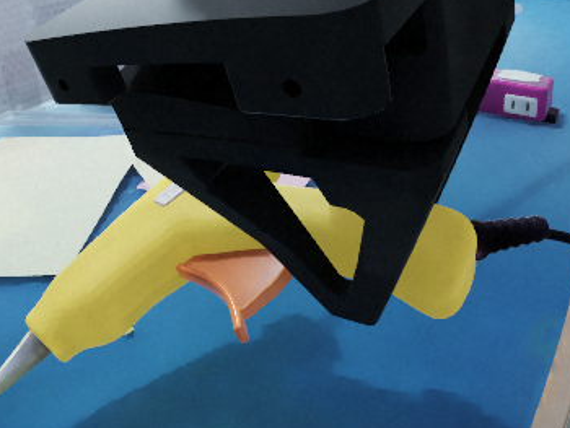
Operator: depth check: the purple power strip at (533, 88) vs pixel (228, 274), which is farther
Robot: the purple power strip at (533, 88)
Operator: Depth reading at the yellow hot glue gun at (173, 223)? In cm, please.
Robot: approximately 16.4cm
Operator: Is pixel (276, 279) or is pixel (425, 153) the farther one from the camera?
Robot: pixel (276, 279)
Operator: Distance from camera: which is greater, pixel (220, 205) or pixel (140, 91)?
Robot: pixel (220, 205)
Operator: please estimate depth for pixel (549, 394)
In cm, please.
Robot: approximately 16.6cm
Operator: Camera-to-pixel (245, 52) range? In cm, please.
Robot: approximately 6.0cm
